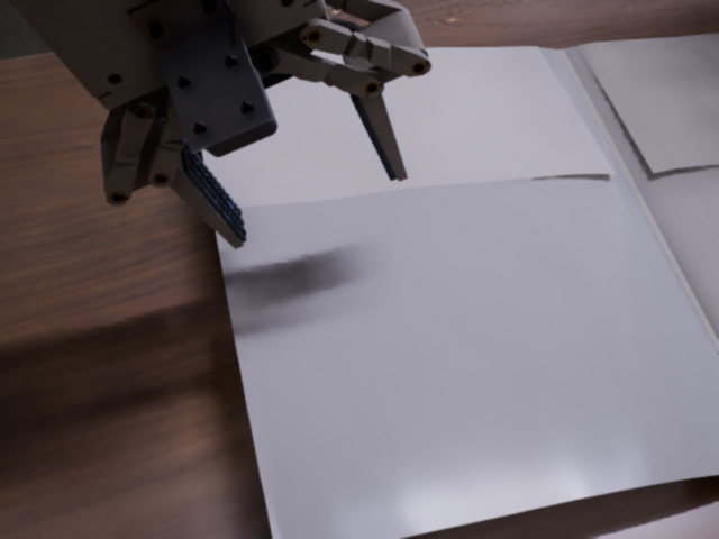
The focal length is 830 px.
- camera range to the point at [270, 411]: 348 mm
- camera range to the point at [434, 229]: 413 mm
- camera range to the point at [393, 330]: 375 mm
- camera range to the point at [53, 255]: 420 mm
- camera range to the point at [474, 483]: 335 mm
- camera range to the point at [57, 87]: 488 mm
